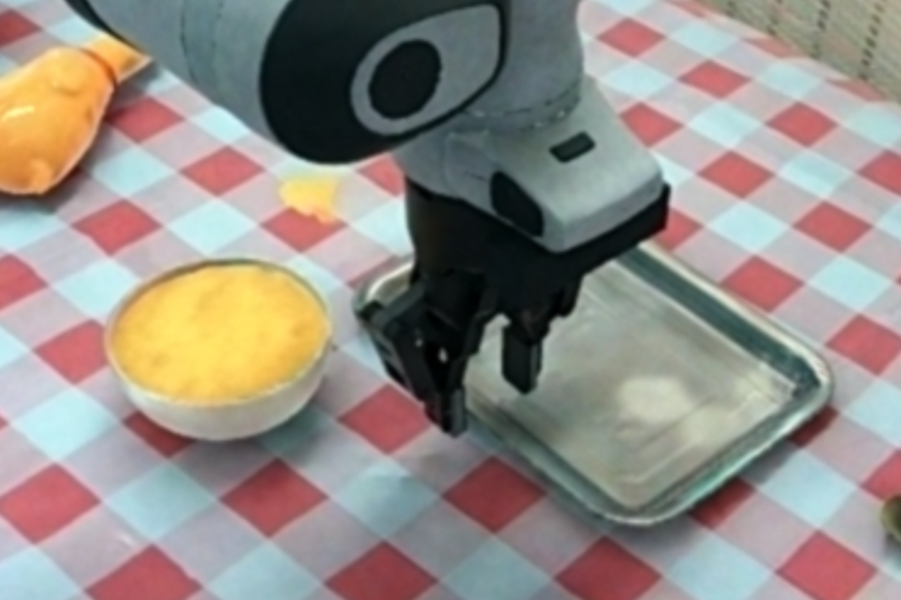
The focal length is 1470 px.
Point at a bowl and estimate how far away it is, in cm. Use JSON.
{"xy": [226, 422], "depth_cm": 74.4}
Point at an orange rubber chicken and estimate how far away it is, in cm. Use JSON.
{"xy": [54, 93], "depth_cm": 90.2}
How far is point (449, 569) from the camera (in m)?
0.740
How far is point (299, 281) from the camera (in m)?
0.808
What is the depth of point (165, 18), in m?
0.542
